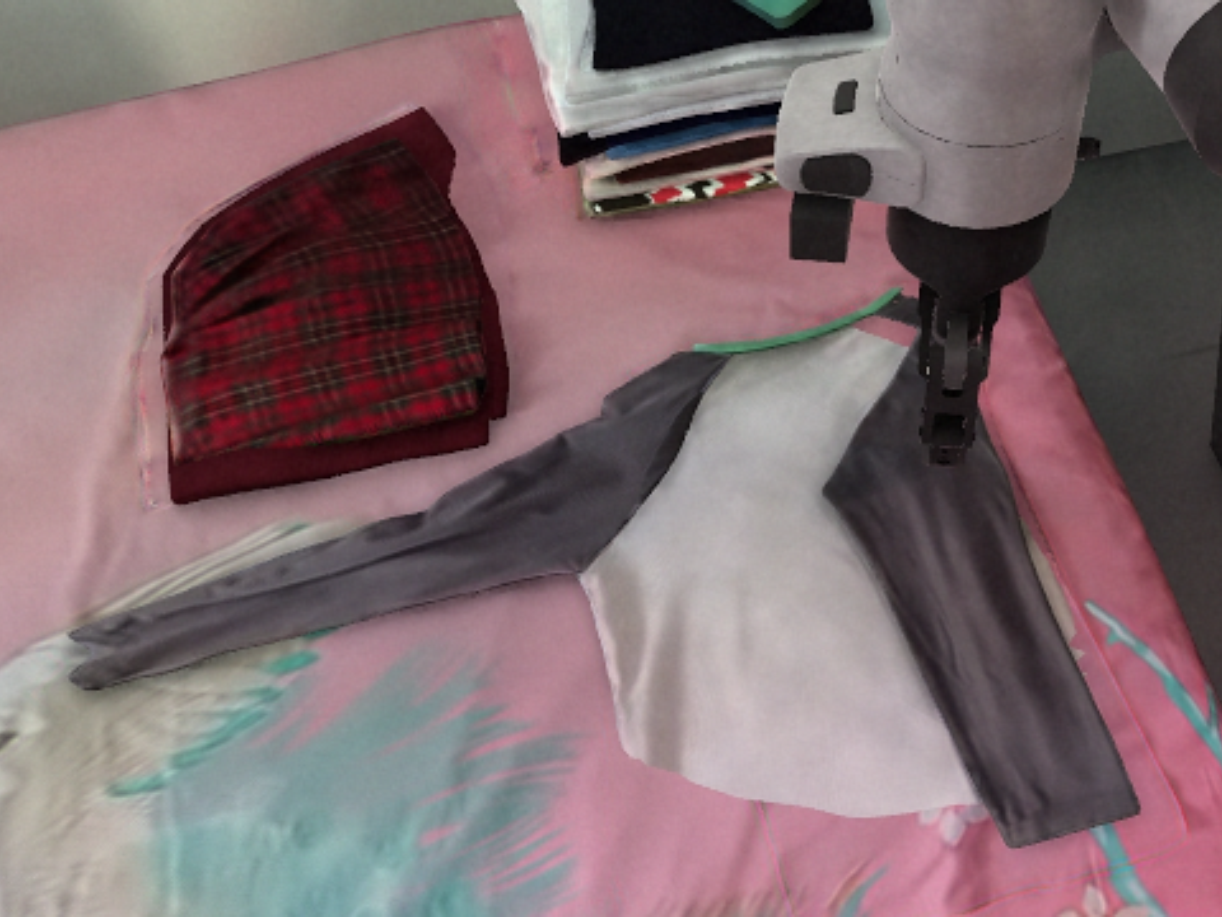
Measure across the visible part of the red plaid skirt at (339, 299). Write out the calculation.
Physical span ~ 24.8 cm
Edge pixels: (163, 336), (486, 270)
Apparent span = sqrt((486 - 163)**2 + (336 - 270)**2) = 330 px
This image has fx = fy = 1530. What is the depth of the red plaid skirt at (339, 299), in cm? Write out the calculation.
Distance = focal length * physical span / apparent span = 1530 * 24.8 / 330 = 115.0 cm
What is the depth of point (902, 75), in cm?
62.4
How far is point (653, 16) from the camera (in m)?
1.149
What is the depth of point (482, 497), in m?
1.050
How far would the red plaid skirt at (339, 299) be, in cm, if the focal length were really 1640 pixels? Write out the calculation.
Distance = focal length * physical span / apparent span = 1640 * 24.8 / 330 = 123.2 cm
